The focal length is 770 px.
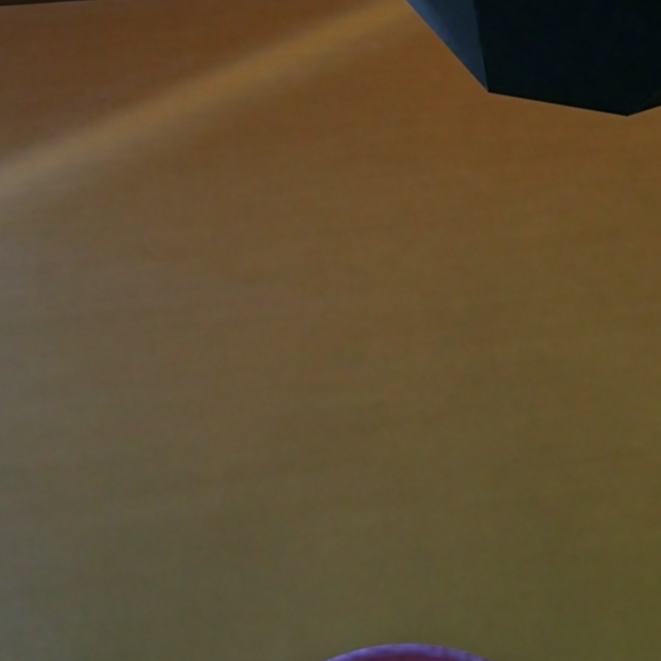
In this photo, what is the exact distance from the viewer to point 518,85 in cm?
2.2

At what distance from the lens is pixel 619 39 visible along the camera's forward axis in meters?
0.020

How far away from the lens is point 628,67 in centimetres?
2.0

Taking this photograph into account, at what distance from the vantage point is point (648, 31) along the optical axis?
0.019m

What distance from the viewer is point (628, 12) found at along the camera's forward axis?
19mm

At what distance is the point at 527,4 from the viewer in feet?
0.064

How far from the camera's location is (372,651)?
0.456ft

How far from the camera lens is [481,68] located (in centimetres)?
2.2

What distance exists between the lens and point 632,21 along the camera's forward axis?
19 mm
